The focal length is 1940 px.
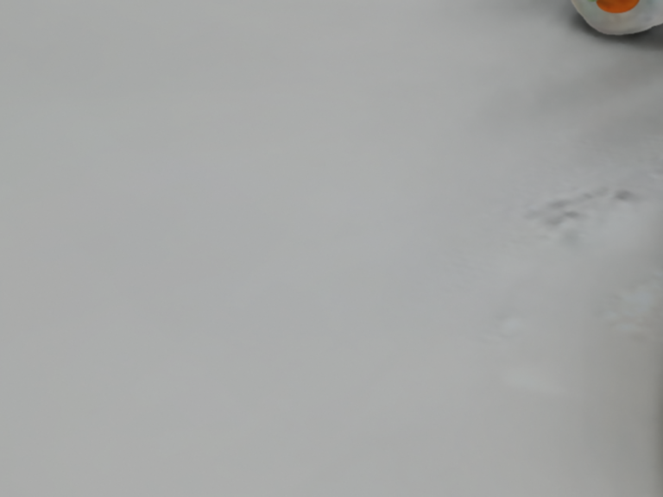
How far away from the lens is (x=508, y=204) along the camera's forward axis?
16.21 inches

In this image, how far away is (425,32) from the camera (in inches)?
19.01

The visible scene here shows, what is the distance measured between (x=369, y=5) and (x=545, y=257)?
4.86 inches

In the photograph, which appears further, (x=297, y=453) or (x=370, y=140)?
(x=370, y=140)

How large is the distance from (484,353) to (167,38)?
0.144 metres

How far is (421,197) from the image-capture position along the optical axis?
412 millimetres

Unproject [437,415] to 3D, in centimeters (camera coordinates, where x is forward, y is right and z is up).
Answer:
(34.5, 1.9, -3.0)

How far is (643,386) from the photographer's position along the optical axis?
357 mm

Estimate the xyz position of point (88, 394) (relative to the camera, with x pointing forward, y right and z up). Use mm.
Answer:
(342, -43, -26)

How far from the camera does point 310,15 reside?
0.487 m

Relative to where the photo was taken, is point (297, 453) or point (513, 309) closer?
point (297, 453)

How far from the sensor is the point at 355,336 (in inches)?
14.34

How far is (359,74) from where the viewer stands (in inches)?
18.10

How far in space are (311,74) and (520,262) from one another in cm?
9.0

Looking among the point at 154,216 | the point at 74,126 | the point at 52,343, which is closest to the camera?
the point at 52,343

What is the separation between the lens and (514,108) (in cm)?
45.1

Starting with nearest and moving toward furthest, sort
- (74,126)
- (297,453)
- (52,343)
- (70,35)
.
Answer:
(297,453)
(52,343)
(74,126)
(70,35)

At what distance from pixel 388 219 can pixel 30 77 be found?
9.8cm

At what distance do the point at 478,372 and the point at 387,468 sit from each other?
35 mm

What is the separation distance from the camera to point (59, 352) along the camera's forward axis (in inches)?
13.89

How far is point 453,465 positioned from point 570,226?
0.089 meters

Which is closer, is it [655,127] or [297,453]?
[297,453]

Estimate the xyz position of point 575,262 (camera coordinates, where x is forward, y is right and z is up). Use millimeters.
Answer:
(393, 49, -3)
